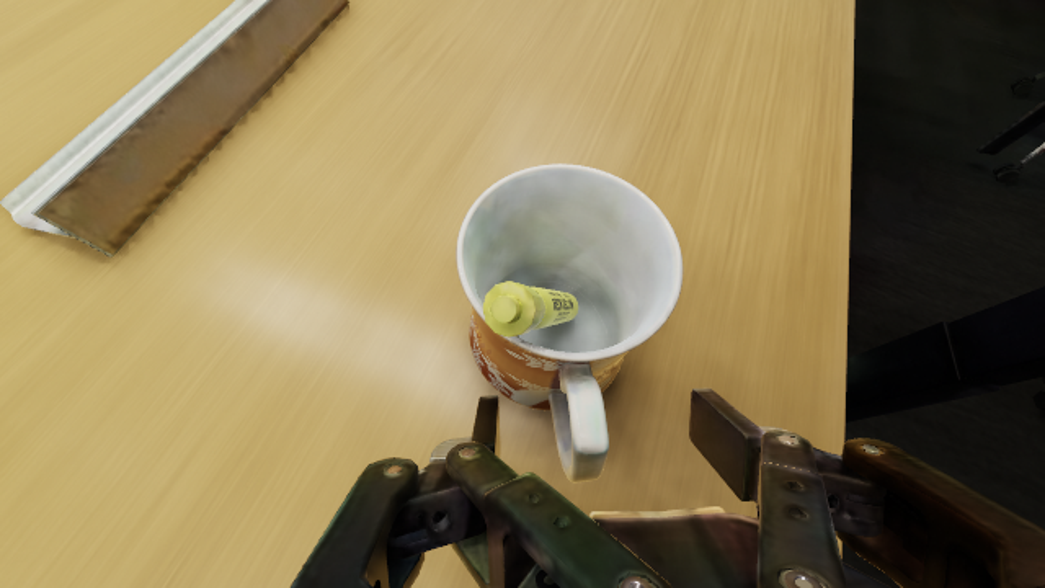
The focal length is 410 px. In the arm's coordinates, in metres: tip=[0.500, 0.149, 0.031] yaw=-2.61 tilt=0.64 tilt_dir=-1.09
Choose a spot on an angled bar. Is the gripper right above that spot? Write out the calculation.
Angled bar: at (128, 188)
Where the gripper would land: (577, 419)
Gap right in the image ≈ -0.266 m
Gap up in the image ≈ 0.152 m
Image right, in the arm's axes = (cos(yaw), sin(yaw)) = (cos(-2.61), sin(-2.61)) = (-0.862, -0.507)
Image up, in the arm's axes = (-sin(yaw), cos(yaw)) = (0.507, -0.862)
Move = gap right × image right + gap up × image up = -0.266 × (-0.862, -0.507) + 0.152 × (0.507, -0.862) = (0.306, 0.004) m
Target = tip + move = (0.500, 0.149) + (0.306, 0.004) = (0.806, 0.153) m
Length of the move = √(0.306² + 0.004²) = 0.306 m
Lined up (within 0.02 m)? 0.306 ≥ 0.02, so no
